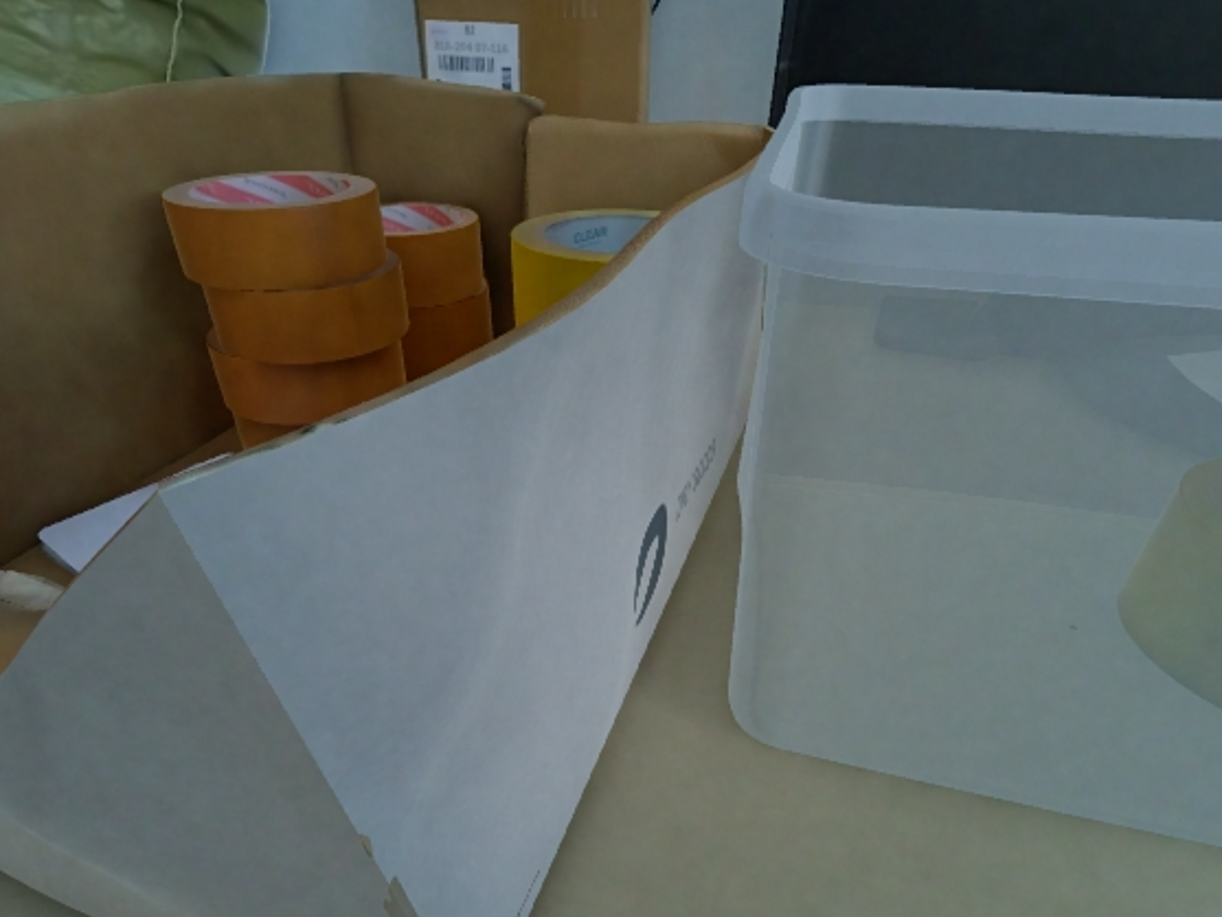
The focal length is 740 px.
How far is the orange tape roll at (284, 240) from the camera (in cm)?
34.4
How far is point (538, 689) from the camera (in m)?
0.202
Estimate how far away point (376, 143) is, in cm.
50.4
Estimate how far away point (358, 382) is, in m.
0.396
